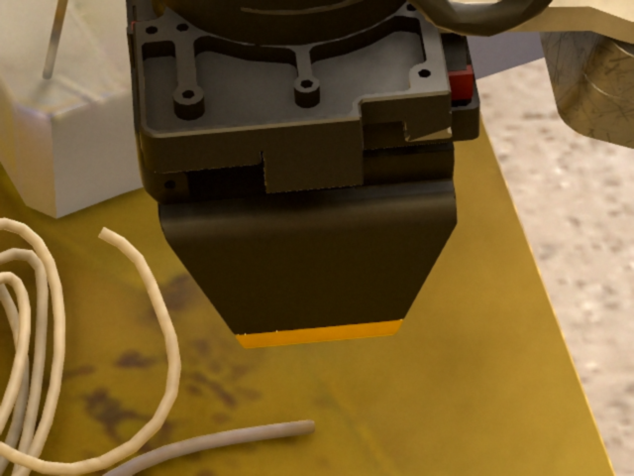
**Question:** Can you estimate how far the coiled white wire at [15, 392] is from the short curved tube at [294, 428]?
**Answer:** 6.9 centimeters

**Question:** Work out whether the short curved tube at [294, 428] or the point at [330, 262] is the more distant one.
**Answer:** the short curved tube at [294, 428]

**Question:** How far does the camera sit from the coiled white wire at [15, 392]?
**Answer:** 61.6 centimeters

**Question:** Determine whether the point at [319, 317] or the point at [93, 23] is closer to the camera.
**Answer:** the point at [319, 317]

